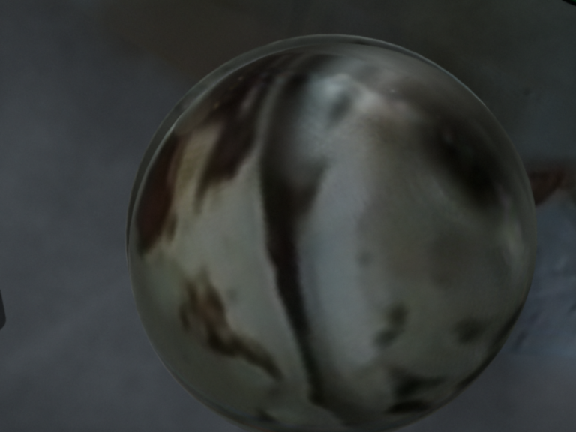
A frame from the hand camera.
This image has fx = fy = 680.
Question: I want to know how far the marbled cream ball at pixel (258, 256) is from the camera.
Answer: The camera depth at the marbled cream ball at pixel (258, 256) is 11.3 cm.

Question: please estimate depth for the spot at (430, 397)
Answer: The camera sees the spot at (430, 397) at a depth of 12.6 cm.

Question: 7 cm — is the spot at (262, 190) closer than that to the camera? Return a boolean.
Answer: False

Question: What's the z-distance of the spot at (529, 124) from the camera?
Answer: Measured from the camera, the spot at (529, 124) is 24.6 cm away.

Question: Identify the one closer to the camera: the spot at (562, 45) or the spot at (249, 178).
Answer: Out of the spot at (562, 45) and the spot at (249, 178), closest to the camera is the spot at (249, 178).

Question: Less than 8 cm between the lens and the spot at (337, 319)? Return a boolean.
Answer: False

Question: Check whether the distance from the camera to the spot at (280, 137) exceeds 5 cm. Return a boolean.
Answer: True

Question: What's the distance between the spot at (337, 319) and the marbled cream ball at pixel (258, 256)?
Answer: Between the spot at (337, 319) and the marbled cream ball at pixel (258, 256), the distance is 1.7 cm.

